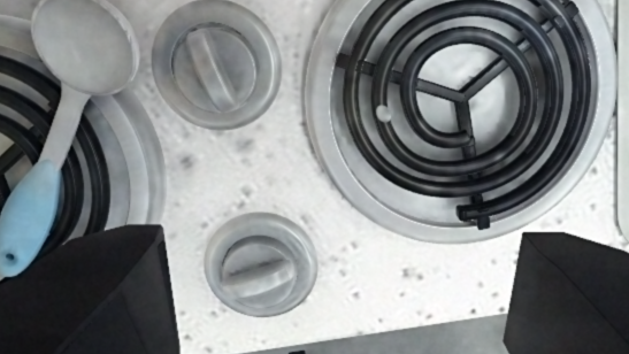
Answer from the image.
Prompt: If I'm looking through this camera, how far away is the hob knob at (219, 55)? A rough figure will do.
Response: Approx. 18 cm.

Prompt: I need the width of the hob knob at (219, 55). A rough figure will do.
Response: Approx. 3 cm.

